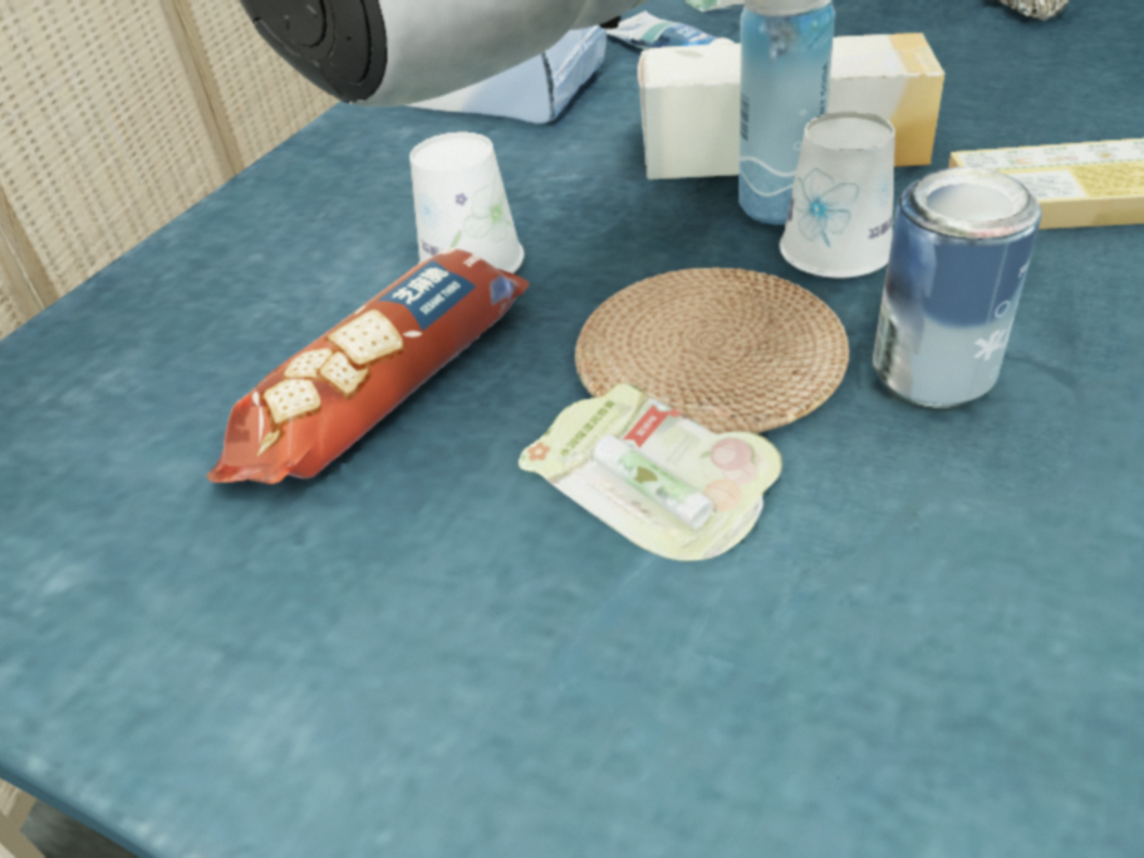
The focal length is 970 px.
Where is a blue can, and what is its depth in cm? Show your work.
Position in the image: (925, 307)
Endpoints: (915, 408), (980, 168)
Size in the image = sqrt((980 - 915)^2 + (408 - 168)^2) = 249 px
True size: about 12.5 cm
Distance from the camera = focal length * true size / size in the image = 970 * 12.5 / 249 = 48.7 cm
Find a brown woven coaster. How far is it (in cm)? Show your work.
Position in the image: (717, 335)
Endpoints: (594, 310), (841, 382)
Size in the image = sqrt((841 - 594)^2 + (382 - 310)^2) = 257 px
True size: about 15.6 cm
Distance from the camera = focal length * true size / size in the image = 970 * 15.6 / 257 = 58.9 cm
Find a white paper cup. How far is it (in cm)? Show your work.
Position in the image: (849, 167)
Endpoints: (834, 276), (840, 111)
Size in the image = sqrt((840 - 834)^2 + (276 - 111)^2) = 165 px
True size: about 10.2 cm
Distance from the camera = focal length * true size / size in the image = 970 * 10.2 / 165 = 60.0 cm
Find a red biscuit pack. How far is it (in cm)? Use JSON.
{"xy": [301, 393], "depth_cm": 49.3}
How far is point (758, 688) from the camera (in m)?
0.402
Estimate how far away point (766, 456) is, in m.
0.488
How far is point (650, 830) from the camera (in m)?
0.362
